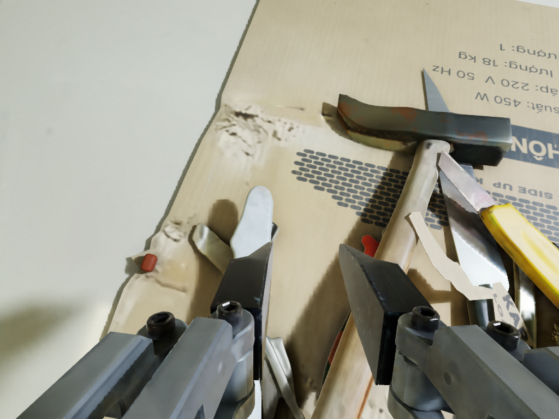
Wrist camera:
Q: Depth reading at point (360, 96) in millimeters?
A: about 355 millimeters
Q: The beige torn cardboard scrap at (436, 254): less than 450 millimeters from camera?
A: yep
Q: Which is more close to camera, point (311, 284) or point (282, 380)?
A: point (282, 380)
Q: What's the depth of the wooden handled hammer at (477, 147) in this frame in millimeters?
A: about 301 millimeters
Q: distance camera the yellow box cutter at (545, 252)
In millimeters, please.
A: about 264 millimeters
